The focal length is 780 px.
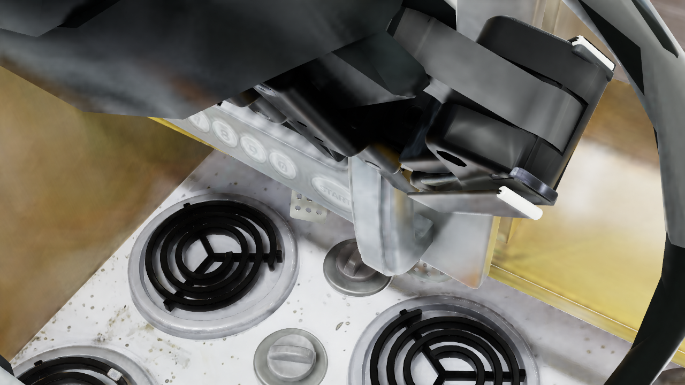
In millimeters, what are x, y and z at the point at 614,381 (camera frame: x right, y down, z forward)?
(34, 24, 98)

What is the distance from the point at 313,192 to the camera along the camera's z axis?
1.098 feet

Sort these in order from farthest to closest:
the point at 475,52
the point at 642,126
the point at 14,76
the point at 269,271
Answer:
the point at 269,271
the point at 14,76
the point at 642,126
the point at 475,52

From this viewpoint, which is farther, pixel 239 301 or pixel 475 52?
pixel 239 301

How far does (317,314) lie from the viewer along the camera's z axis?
58.9cm

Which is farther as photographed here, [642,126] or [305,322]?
[305,322]

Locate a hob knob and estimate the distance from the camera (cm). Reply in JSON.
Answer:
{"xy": [282, 357], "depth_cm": 55.1}

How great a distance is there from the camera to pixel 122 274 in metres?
0.62

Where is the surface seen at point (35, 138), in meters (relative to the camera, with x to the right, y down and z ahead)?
(-0.199, -0.035, 0.505)

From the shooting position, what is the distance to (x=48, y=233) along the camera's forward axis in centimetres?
55.3

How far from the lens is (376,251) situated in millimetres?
270

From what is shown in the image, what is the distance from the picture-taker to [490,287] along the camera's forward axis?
599mm

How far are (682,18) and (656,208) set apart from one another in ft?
0.28

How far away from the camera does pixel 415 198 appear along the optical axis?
183 millimetres

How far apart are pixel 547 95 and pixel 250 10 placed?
5.9cm

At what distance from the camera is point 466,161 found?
135mm

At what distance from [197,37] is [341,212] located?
0.24m

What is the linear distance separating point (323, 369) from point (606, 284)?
0.29 meters
